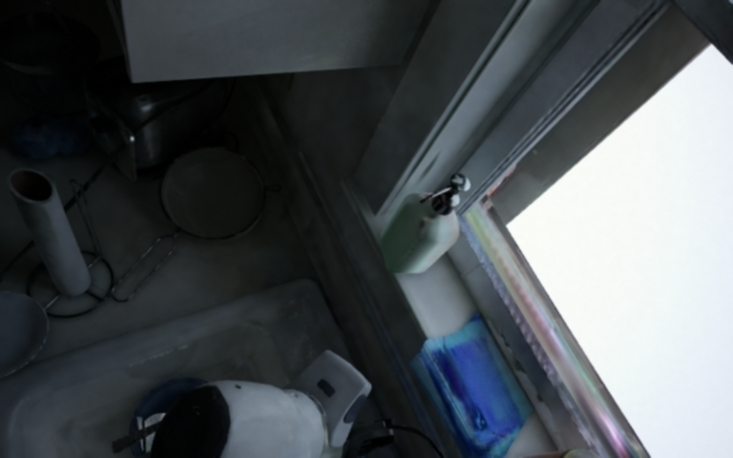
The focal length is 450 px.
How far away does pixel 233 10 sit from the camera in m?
0.423

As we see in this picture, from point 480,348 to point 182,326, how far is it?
1.641ft

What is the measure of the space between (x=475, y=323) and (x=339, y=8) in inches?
18.37

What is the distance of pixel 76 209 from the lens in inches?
32.68

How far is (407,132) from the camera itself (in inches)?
23.31

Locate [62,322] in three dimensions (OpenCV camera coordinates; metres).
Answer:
(-0.498, 0.154, 0.731)

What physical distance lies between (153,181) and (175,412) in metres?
0.688

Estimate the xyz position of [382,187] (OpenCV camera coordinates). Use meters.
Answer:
(0.024, -0.063, 0.677)

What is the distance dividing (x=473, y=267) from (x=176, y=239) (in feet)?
1.853

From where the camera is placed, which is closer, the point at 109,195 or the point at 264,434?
the point at 264,434

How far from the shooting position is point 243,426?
1.047 feet

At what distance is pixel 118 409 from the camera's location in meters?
0.836

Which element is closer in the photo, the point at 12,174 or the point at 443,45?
the point at 443,45

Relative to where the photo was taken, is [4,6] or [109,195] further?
[4,6]

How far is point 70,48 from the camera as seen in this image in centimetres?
84.9

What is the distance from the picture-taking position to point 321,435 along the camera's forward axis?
0.404 meters

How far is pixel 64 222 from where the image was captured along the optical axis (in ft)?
1.951

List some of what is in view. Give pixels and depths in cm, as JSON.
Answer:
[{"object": "crumpled blue rag", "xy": [54, 132], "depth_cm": 82.0}, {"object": "flat blue rectangle", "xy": [466, 370], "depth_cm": 63.1}, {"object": "paper towel holder", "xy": [42, 216], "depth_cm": 55.2}, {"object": "sash", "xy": [548, 97], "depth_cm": 50.4}, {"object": "sieve", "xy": [188, 198], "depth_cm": 90.1}]
